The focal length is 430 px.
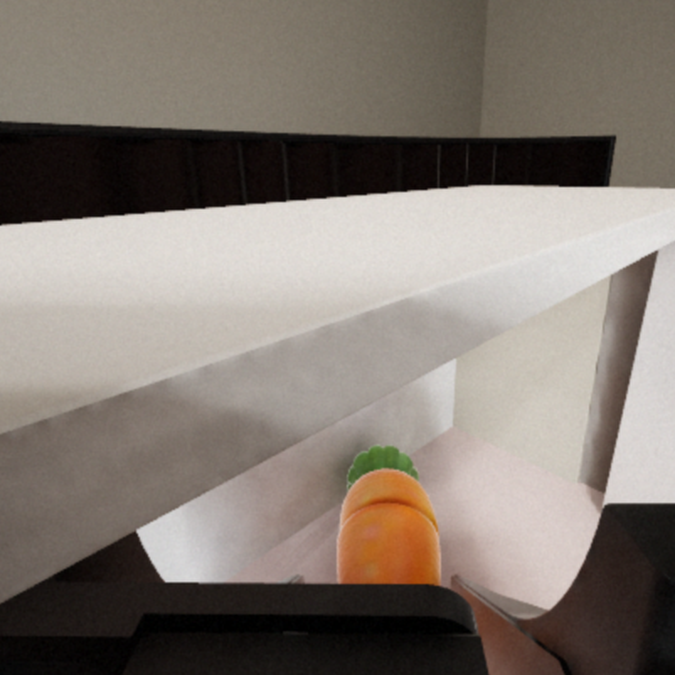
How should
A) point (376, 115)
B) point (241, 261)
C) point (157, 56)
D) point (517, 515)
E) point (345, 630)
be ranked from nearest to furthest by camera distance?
point (345, 630) → point (241, 261) → point (517, 515) → point (157, 56) → point (376, 115)

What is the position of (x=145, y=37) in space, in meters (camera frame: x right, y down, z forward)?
(-0.521, -0.820, 1.159)

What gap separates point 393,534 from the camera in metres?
0.142

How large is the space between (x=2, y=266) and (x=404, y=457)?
15.9 centimetres

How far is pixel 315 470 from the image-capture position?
189 mm

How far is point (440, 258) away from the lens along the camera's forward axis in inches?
2.34

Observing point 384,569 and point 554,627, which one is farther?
point 384,569

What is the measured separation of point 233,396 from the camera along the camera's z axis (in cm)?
3.3

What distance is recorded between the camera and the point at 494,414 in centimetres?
23.2

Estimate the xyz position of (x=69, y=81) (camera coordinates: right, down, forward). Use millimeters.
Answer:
(-669, -645, 1087)

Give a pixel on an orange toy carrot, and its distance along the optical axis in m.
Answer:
(398, 549), 0.137 m

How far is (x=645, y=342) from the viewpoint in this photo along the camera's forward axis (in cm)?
14.9

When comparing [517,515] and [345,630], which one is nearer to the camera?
[345,630]

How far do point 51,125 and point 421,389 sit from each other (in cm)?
76.8

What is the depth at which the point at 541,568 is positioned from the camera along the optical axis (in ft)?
0.548

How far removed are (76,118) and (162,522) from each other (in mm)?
1305

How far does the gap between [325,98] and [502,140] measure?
0.708 meters

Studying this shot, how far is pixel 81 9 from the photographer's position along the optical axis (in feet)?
3.475
